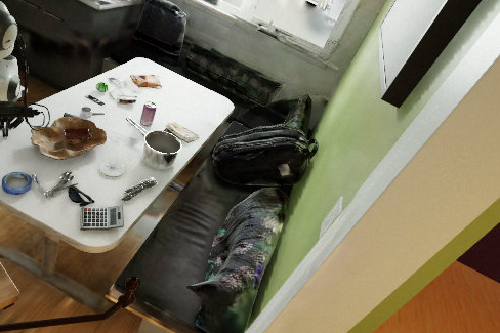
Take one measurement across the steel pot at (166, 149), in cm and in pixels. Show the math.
Actual size ~ 14.8 cm
Opposite edges: (143, 160), (154, 131)
Apparent size = sqrt((154 - 143)**2 + (160 - 131)**2) = 31 px
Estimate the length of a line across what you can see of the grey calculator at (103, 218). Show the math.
Actual size ~ 14.8 cm
Opposite edges: (80, 218), (123, 218)
Apparent size = 123 - 80 = 43 px
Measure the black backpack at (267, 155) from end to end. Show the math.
Actual size ~ 58.0 cm
Opposite edges: (212, 155), (314, 155)
Apparent size = 314 - 212 = 102 px
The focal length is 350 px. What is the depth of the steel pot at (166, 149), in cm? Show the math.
Distance from the camera = focal length * actual size / apparent size = 350 * 14.8 / 31 = 167.1 cm
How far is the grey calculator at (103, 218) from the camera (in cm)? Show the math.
Distance from the camera = focal length * actual size / apparent size = 350 * 14.8 / 43 = 120.5 cm
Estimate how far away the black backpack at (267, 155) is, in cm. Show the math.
Distance from the camera = focal length * actual size / apparent size = 350 * 58.0 / 102 = 199.0 cm
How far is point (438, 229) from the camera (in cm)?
61.8
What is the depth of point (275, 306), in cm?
90.4
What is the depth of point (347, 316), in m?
0.783
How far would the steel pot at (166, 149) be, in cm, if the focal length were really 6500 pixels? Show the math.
Distance from the camera = focal length * actual size / apparent size = 6500 * 14.8 / 31 = 3103.2 cm
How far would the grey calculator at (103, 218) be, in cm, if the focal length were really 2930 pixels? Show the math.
Distance from the camera = focal length * actual size / apparent size = 2930 * 14.8 / 43 = 1008.5 cm
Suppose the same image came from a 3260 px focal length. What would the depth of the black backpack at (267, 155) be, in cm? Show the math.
Distance from the camera = focal length * actual size / apparent size = 3260 * 58.0 / 102 = 1853.7 cm
